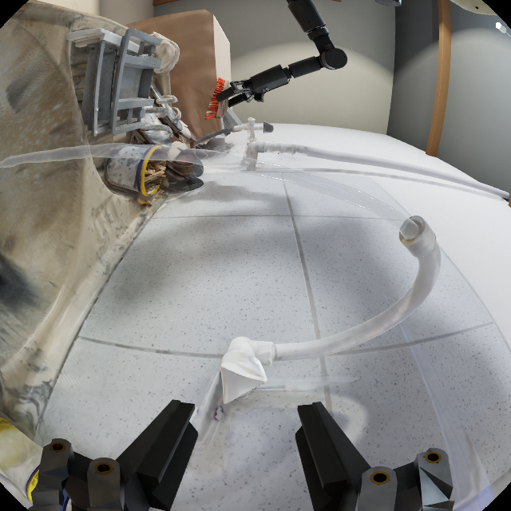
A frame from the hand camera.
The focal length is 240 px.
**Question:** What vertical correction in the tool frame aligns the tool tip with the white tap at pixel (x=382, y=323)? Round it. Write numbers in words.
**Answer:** Up by three centimetres.

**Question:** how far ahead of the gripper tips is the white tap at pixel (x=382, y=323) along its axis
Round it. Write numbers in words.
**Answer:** Nine centimetres.

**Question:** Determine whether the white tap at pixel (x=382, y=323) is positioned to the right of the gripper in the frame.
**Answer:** Yes.

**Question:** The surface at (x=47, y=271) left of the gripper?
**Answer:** Yes.

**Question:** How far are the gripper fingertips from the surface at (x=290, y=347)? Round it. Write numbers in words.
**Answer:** Twelve centimetres.

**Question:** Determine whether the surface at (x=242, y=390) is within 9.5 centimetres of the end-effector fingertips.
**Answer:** Yes.

